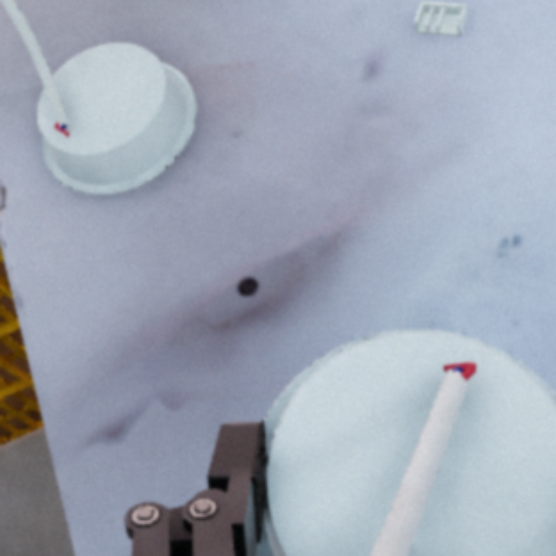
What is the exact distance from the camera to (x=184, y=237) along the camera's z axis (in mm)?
367

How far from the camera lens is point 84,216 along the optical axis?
386 mm

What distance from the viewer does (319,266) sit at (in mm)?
344

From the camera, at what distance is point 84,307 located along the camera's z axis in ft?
1.192

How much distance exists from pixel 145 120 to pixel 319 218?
8.5 centimetres

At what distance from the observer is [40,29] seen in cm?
45.0

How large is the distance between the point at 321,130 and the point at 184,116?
0.204 ft

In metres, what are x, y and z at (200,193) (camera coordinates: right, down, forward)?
(-0.032, -0.035, 0.376)

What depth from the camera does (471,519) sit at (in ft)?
0.519

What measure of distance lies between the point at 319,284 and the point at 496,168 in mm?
83

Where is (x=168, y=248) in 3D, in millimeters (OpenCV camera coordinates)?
(-45, -11, 367)

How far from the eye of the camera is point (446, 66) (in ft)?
1.232

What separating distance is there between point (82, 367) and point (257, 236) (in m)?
0.087

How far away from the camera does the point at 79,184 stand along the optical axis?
0.392 metres

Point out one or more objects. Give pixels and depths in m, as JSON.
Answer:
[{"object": "white round lamp housing", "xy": [106, 98], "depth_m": 0.387}]
